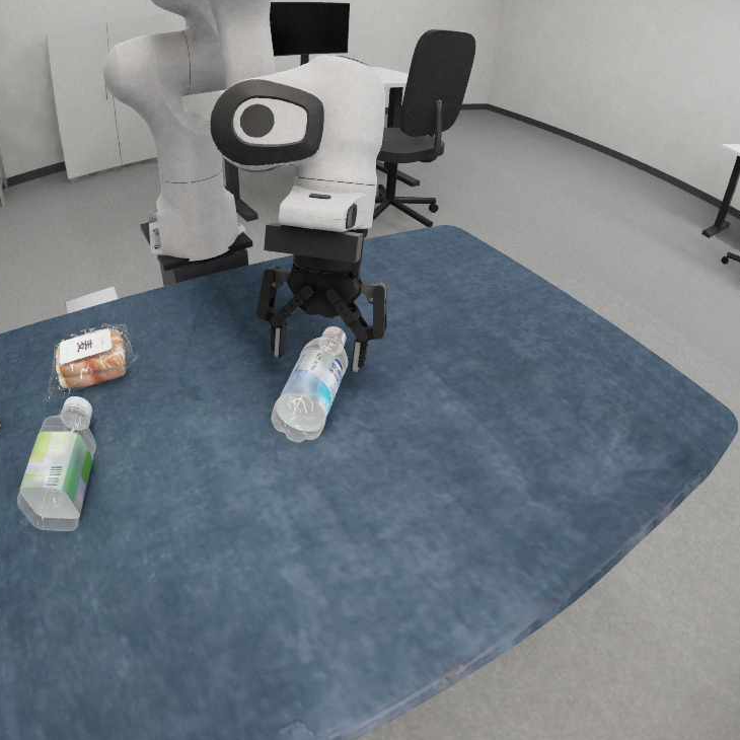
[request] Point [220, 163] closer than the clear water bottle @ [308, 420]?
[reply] nope
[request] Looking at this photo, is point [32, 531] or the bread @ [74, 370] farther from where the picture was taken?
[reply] the bread @ [74, 370]
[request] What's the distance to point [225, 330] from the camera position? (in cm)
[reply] 67.0 centimeters
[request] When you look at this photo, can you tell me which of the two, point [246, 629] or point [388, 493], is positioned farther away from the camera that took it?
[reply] point [388, 493]
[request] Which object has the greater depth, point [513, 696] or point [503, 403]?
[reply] point [513, 696]
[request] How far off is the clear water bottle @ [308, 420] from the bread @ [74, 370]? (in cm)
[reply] 31.0 centimeters
